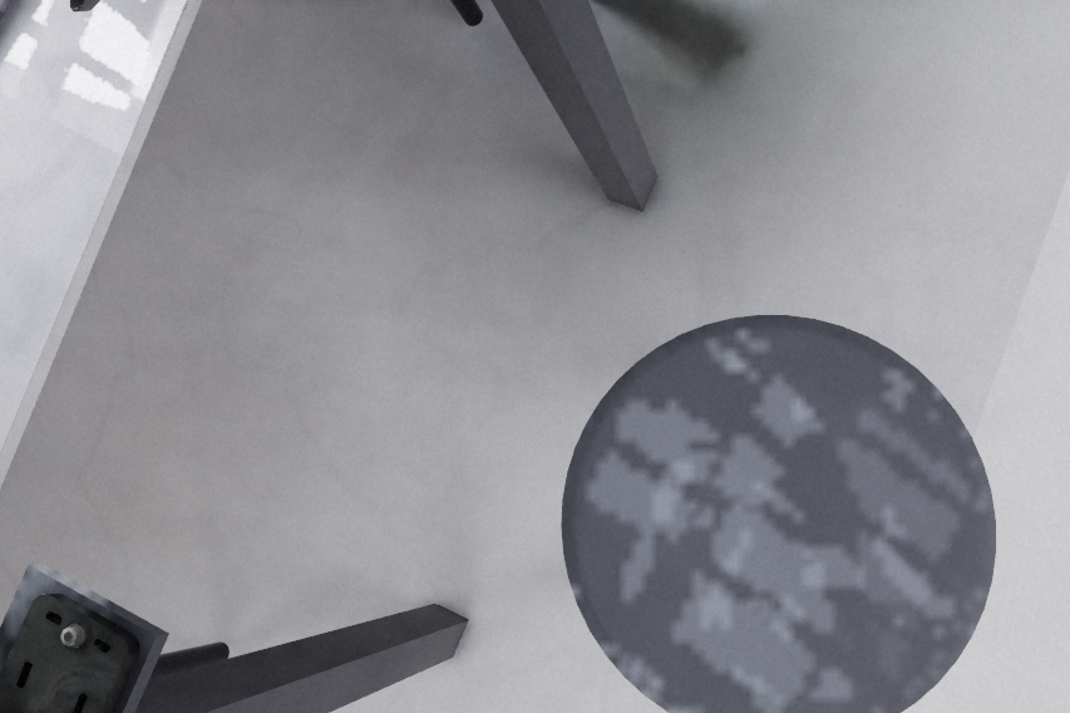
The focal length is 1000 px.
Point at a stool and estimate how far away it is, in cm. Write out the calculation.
Location: (821, 537)
Edges: (562, 519), (995, 519)
Apparent size = 995 - 562 = 433 px
Real size ~ 32.6 cm
Depth = focal length * real size / apparent size = 1000 * 32.6 / 433 = 75.3 cm
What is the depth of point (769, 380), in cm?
77.8
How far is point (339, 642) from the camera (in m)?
0.97
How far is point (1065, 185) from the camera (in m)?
1.19
